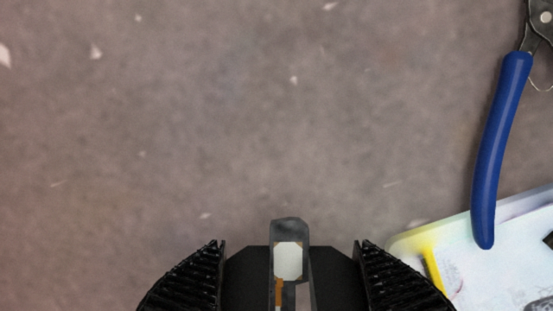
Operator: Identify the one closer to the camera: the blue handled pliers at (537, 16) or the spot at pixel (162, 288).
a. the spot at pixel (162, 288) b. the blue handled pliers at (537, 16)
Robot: a. the spot at pixel (162, 288)
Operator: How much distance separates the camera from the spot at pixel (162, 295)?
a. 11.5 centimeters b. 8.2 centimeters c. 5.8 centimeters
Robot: a. 11.5 centimeters
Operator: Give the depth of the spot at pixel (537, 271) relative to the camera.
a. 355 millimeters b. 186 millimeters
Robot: b. 186 millimeters
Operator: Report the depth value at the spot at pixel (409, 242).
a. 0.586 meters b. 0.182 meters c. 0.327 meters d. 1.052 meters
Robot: b. 0.182 meters
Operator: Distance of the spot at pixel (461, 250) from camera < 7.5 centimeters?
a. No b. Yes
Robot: a. No
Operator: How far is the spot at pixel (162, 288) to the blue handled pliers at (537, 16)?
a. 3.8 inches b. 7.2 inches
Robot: b. 7.2 inches
